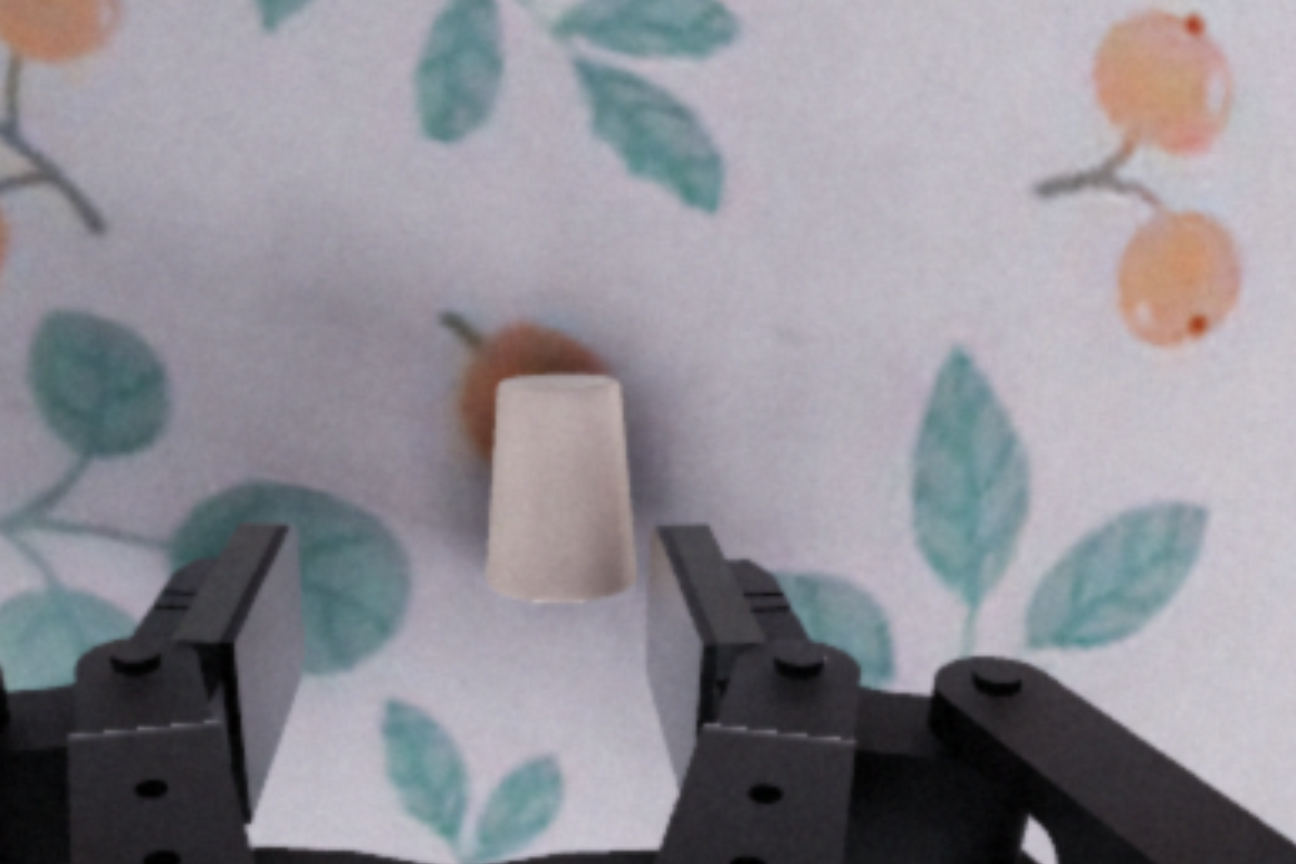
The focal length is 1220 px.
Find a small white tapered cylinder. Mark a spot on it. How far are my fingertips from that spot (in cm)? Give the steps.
Where the fingertips would meet: at (472, 609), depth ≈ 15.0 cm
Small white tapered cylinder: at (581, 463), depth ≈ 15.3 cm
Ahead = object depth − fingertip depth = 15.3 − 15.0 = 0.3 cm
Right of the fingertips ≈ 1.4 cm
Down from the fingertips ≈ -1.8 cm
Total distance = √(ahead² + right² + down²) = √(0.3² + 1.4² + (-1.8)²) = 2.3 cm
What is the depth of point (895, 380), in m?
0.17
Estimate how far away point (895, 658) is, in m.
0.18
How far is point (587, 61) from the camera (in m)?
0.16
